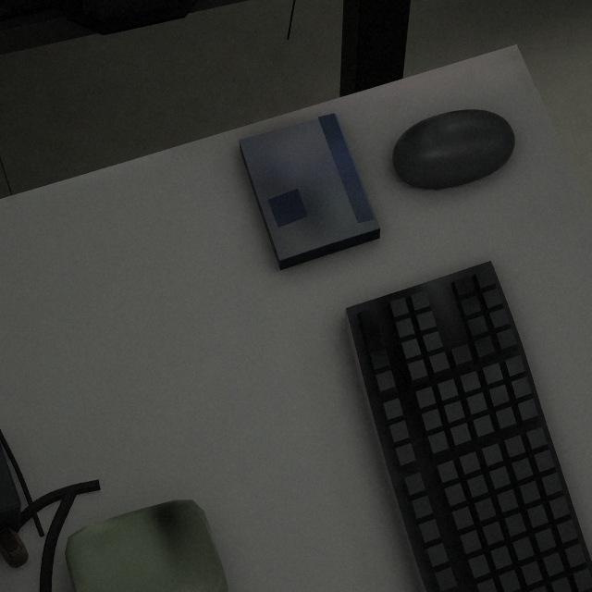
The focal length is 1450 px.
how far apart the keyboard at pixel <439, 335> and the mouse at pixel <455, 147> 15.2 centimeters
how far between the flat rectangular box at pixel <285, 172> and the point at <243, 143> 4.1 centimeters
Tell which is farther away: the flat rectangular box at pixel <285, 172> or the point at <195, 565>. the flat rectangular box at pixel <285, 172>
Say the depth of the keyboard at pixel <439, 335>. 102.4 centimeters
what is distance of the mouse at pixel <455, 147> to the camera 108.5 centimeters
